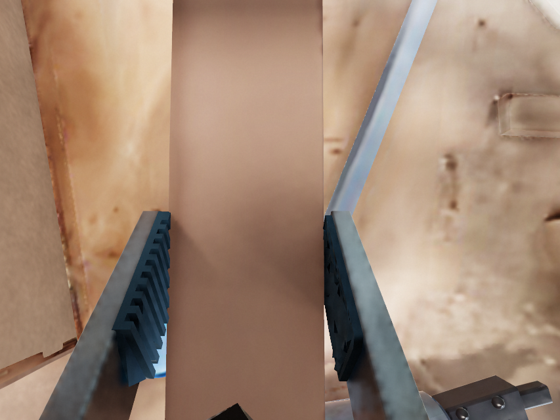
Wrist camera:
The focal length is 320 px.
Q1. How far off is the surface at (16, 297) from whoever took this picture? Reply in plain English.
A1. Its depth is about 24.6 cm.

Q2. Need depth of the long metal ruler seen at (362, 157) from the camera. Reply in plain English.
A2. I'd estimate 35.4 cm.

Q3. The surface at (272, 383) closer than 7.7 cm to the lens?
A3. Nope.

